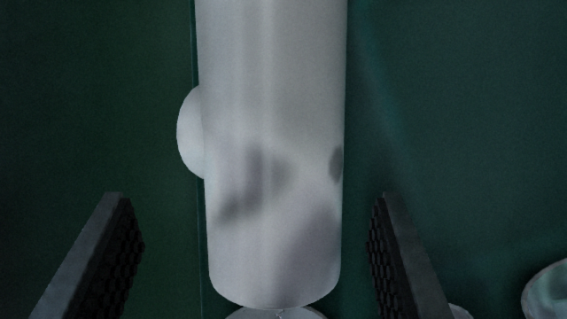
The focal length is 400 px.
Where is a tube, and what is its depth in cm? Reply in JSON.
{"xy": [281, 193], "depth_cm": 11.1}
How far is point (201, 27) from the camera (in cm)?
11.1
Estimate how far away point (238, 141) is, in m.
0.109
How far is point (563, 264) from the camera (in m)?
0.130
